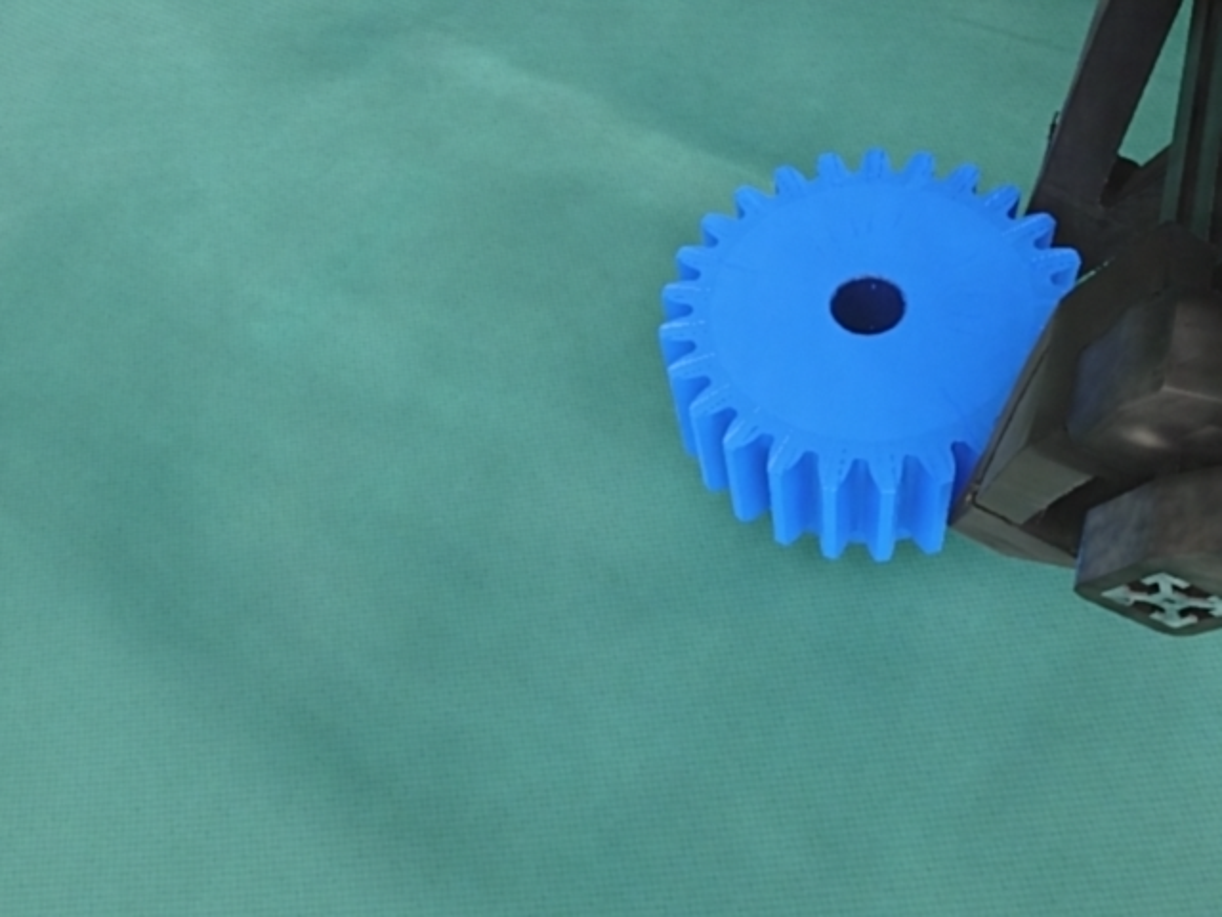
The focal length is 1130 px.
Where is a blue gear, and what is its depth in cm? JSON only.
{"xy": [837, 411], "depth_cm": 20.7}
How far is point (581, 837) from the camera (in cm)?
22.8
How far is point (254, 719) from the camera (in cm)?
25.1
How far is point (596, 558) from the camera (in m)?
0.259
